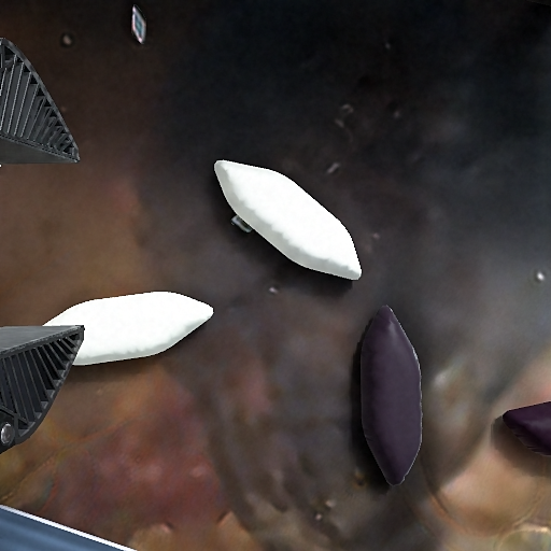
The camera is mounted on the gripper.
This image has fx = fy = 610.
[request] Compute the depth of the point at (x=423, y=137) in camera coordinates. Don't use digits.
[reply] Twenty-seven centimetres.
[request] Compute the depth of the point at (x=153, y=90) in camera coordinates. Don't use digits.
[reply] Twenty-six centimetres.
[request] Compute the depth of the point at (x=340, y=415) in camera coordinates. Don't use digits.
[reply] Twenty-seven centimetres.
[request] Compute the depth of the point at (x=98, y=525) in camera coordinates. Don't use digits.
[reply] Twenty-six centimetres.
